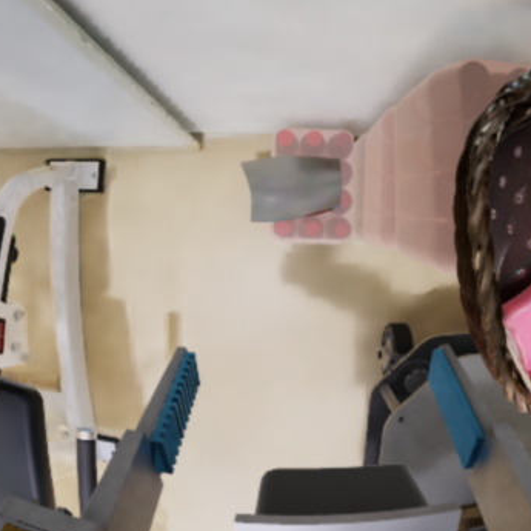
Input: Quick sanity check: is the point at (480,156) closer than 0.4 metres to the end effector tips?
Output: Yes.
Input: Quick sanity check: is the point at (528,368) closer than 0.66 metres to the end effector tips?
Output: Yes.
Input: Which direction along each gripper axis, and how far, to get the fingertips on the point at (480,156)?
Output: Right 0.121 metres / up 0.061 metres / forward 0.138 metres.
